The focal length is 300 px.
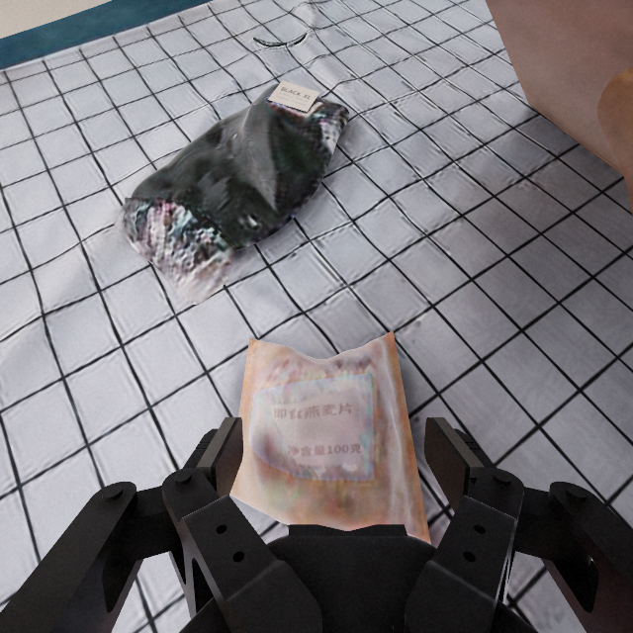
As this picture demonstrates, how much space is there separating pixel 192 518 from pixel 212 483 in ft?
0.100

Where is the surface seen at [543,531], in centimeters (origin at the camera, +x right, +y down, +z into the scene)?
(6.6, 6.3, 8.9)

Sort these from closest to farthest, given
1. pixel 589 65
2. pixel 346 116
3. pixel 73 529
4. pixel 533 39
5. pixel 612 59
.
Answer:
pixel 73 529
pixel 612 59
pixel 589 65
pixel 533 39
pixel 346 116

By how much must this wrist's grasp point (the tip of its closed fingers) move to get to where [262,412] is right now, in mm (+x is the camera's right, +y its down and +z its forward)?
(-35, -7, 2)

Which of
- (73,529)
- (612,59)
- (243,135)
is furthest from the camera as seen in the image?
(243,135)

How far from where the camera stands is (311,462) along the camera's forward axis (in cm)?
12.9

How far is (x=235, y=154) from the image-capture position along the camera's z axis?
23.7 cm

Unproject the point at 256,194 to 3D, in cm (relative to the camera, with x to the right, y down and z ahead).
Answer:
(-4.3, -8.7, 21.6)

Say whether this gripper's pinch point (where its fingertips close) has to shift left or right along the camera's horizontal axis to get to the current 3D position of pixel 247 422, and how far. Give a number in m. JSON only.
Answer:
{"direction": "left", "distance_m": 0.046}

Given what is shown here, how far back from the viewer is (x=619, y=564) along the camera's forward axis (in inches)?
2.72

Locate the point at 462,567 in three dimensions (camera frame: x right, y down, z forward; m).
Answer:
(0.031, 0.052, 0.063)

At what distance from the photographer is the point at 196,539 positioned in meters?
0.070

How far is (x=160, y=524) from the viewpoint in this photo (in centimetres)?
9.0

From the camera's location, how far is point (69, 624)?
0.062 metres

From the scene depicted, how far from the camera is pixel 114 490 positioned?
90 mm

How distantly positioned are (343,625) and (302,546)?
1.9cm

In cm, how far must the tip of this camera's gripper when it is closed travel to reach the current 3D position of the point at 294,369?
3.4

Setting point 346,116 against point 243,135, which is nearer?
point 243,135

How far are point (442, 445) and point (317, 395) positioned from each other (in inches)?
2.20

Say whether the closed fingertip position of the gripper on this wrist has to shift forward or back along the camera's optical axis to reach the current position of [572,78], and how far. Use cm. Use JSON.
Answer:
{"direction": "forward", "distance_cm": 2.1}

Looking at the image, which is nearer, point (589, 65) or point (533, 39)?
point (589, 65)

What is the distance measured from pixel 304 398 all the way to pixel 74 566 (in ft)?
0.288

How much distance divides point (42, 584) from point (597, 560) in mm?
127

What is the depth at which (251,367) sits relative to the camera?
0.185 m

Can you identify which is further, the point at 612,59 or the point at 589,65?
the point at 589,65

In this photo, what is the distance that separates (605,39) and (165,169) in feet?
0.839

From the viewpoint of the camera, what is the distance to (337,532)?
3.13 inches
